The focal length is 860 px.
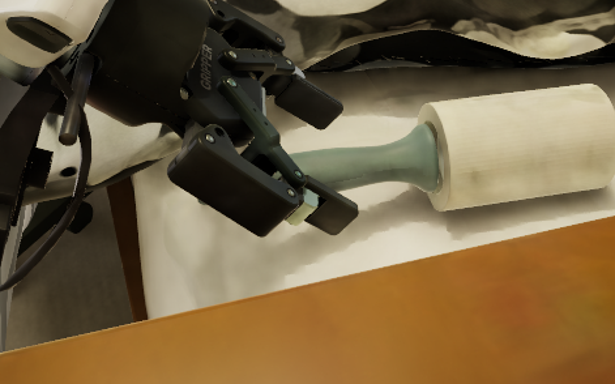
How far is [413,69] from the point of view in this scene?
0.61 metres

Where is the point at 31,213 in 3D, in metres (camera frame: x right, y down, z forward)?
(-0.297, 0.023, 0.937)

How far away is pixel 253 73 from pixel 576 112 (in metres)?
0.18

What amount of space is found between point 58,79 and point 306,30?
0.695 ft

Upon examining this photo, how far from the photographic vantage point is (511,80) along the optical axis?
23.48 inches

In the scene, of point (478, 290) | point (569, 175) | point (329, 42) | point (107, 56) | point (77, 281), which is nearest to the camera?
point (478, 290)

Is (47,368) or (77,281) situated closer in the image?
(47,368)

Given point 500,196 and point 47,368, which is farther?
point 500,196

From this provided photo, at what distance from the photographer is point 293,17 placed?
0.55 meters

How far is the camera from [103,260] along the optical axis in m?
1.51

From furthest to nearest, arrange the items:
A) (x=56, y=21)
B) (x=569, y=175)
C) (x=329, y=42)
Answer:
(x=329, y=42)
(x=569, y=175)
(x=56, y=21)

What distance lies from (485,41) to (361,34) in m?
0.08

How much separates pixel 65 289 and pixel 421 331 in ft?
4.26

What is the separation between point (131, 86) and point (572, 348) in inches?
9.63

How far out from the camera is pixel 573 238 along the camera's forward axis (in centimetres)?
26.9

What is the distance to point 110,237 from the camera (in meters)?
1.55

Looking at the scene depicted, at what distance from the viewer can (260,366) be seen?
0.762ft

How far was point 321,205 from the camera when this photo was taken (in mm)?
445

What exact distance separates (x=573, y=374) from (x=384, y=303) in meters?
0.06

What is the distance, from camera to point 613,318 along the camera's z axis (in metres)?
0.24

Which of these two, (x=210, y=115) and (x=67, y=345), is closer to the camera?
(x=67, y=345)

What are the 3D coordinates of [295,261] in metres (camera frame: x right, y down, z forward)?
(-0.007, 0.041, 0.502)

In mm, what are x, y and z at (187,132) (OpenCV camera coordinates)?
(-58, -28, 416)
